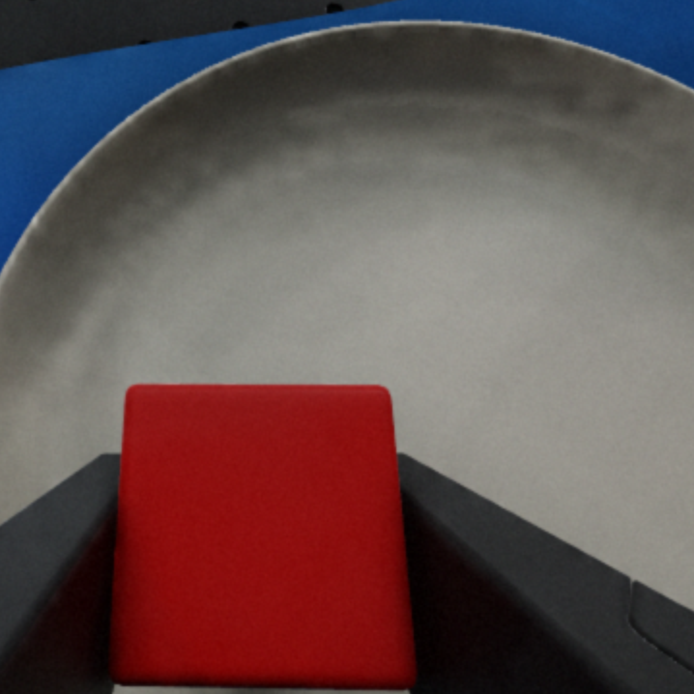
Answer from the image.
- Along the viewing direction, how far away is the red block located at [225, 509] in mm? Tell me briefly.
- Roughly 72 millimeters from the viewpoint.
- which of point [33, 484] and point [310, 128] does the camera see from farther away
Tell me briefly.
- Point [310, 128] is deeper.
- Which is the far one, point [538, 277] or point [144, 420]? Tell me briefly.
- Point [538, 277] sits farther back.
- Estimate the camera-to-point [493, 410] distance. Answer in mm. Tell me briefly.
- About 168 millimeters from the camera.
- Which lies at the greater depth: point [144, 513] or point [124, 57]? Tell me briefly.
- Point [124, 57] is further.
